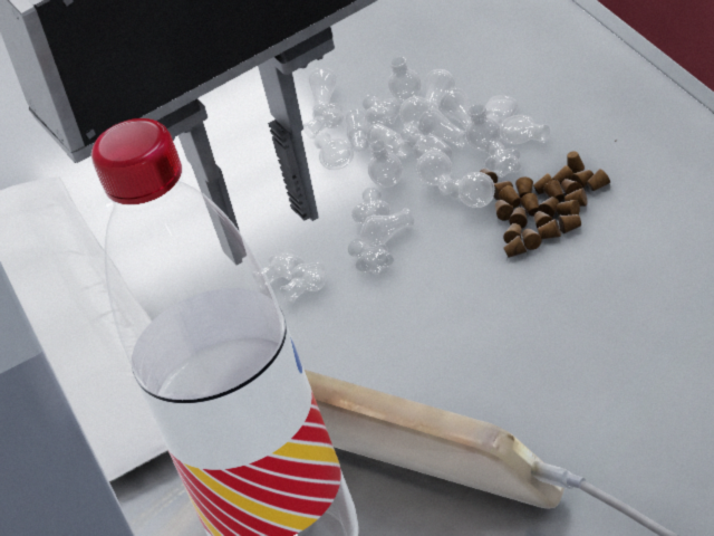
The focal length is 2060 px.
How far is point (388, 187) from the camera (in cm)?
108.5
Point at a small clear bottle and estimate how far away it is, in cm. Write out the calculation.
Location: (440, 162)
Opposite edges: (417, 173), (451, 173)
Size in pixels = 451 - 417 = 34 px
Real size ≈ 1.8 cm
Distance = focal length · real size / size in pixels = 2060 · 1.8 / 34 = 109.1 cm
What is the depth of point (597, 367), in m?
0.940
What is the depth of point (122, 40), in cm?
81.0
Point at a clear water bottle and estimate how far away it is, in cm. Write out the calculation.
Location: (200, 402)
Opposite edges: (143, 395), (292, 338)
Size in pixels = √((292 - 143)² + (395 - 338)²) = 160 px
Real size ≈ 6.3 cm
Distance = focal length · real size / size in pixels = 2060 · 6.3 / 160 = 81.1 cm
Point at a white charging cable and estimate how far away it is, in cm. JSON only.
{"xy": [562, 476], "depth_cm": 83.4}
